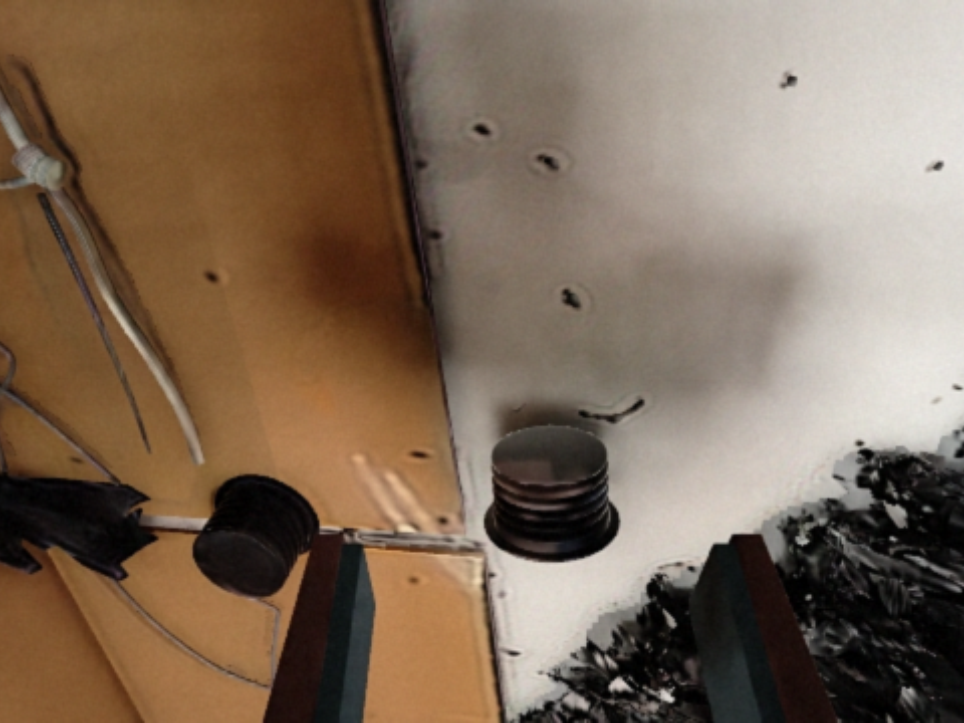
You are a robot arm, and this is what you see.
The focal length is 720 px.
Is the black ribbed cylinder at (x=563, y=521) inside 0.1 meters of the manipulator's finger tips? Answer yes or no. Yes.
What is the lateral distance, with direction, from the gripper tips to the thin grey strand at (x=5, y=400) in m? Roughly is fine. Left by 0.17 meters.
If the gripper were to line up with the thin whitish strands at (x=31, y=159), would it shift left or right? Left.
